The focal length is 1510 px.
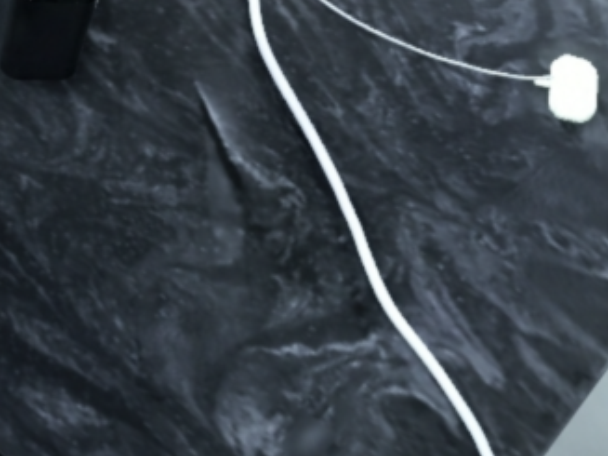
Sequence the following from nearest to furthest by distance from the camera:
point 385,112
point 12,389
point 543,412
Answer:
point 12,389 → point 543,412 → point 385,112

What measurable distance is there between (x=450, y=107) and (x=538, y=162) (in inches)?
3.31

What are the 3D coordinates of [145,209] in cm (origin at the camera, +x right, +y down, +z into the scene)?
(-11.5, -1.4, 111.7)

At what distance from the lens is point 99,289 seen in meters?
1.08

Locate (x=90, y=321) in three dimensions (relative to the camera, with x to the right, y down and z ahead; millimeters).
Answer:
(-148, 64, 1071)

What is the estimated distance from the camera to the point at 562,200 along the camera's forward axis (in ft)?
3.95

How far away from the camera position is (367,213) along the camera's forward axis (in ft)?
3.80

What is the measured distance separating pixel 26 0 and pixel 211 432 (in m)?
0.32

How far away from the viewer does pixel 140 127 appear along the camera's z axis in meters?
1.14

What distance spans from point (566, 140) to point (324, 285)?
0.831 ft

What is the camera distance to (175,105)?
1.16m

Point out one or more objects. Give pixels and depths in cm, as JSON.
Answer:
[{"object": "small white charging case", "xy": [571, 77], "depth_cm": 122.8}, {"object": "white power cable", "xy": [317, 147], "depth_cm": 115.7}]

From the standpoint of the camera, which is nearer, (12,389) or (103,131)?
(12,389)

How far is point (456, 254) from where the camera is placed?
1.16 metres

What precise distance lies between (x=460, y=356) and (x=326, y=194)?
0.524 feet

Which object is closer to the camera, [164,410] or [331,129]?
[164,410]

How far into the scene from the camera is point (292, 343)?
109.8cm

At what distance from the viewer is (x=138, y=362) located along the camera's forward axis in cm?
106.6
